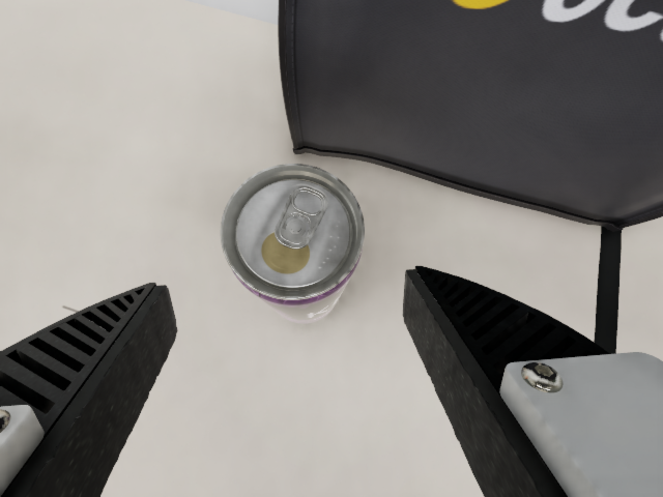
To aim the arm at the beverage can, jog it 0.1 in to the right and 0.6 in up.
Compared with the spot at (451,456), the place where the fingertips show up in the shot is higher.
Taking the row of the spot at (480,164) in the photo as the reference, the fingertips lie below it.
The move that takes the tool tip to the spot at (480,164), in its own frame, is 5.6 in to the right, 0.9 in up and 5.6 in forward.
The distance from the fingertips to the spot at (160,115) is 10.7 in.
